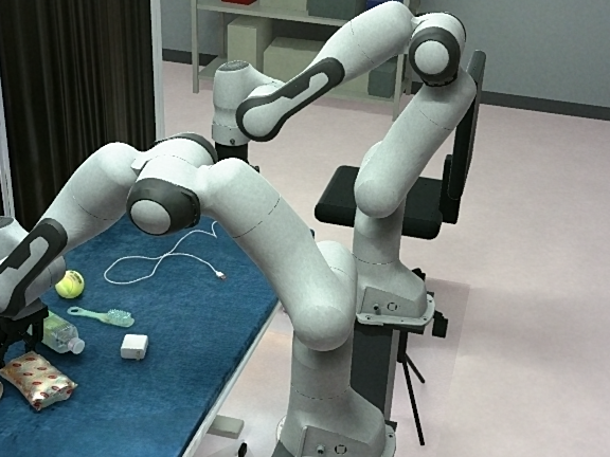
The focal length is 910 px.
- Compared with the black tripod seen at (404, 340), is the brush seen at (112, 315) closer to the camera? Answer yes or no.
- yes
- So is the spot at (144, 388) further from the camera than 270 centimetres, would you say? Answer yes or no.
- no
- what is distance of the spot at (220, 126) to the camera
A rough figure will do. Say it as you would aloud.
- two hundred two centimetres
- In this picture, how far from the camera is the spot at (222, 435)? A rough figure will do. Say it as you would aloud.
- two hundred seventy-nine centimetres
- How far would I have to move to get from the black tripod seen at (404, 340) to the brush seen at (112, 315) in a straight line? A rough figure will do. Say it as you would aloud.
- one hundred five centimetres
- So how far away from us is the spot at (55, 329) in this picture? A rough figure will do. Say it as you would aloud.
- one hundred ninety-five centimetres
